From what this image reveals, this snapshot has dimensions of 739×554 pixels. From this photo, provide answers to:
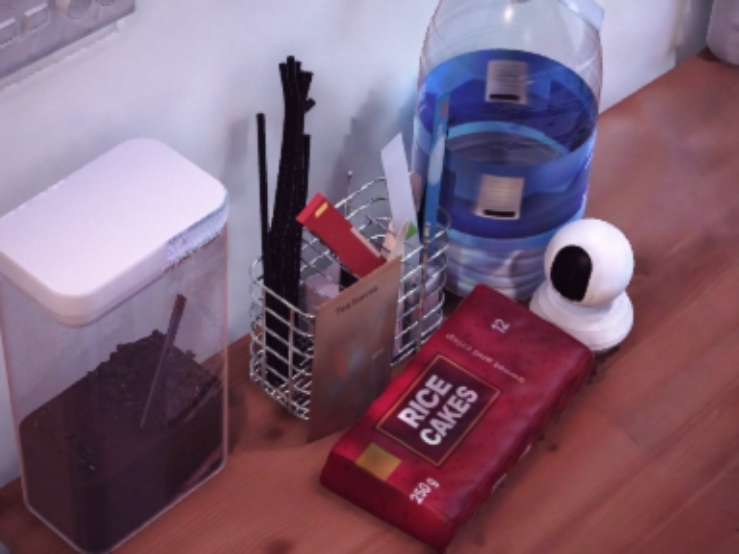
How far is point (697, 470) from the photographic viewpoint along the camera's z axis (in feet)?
5.651

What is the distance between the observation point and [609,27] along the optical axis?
6.556 feet

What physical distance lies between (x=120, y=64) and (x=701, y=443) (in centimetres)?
57.9

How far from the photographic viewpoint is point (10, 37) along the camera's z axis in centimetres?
141.8

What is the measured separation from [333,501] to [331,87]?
33.7 cm

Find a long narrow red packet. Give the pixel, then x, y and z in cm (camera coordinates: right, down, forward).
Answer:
[351, 249], at (-1.4, -2.2, 167.0)

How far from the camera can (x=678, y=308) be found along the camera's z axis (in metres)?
1.854

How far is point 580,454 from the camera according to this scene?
1729 millimetres

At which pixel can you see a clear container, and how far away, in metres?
(137, 393), 1.542 metres

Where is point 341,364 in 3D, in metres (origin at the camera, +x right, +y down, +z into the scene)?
(-0.022, 0.070, 1.683)

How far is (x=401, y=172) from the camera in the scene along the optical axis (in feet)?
5.536

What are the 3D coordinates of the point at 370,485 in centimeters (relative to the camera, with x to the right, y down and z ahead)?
(0.1, 16.4, 166.3)

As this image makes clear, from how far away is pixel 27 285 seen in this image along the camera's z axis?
4.758ft

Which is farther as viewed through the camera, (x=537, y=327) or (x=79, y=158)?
(x=537, y=327)

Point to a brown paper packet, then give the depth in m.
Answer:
(345,339), 1.670 m

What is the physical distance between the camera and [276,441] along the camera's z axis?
5.668 feet

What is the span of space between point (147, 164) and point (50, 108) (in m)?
0.080

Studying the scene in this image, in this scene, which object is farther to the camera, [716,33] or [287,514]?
[716,33]

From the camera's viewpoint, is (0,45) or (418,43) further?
(418,43)

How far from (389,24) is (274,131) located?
134mm
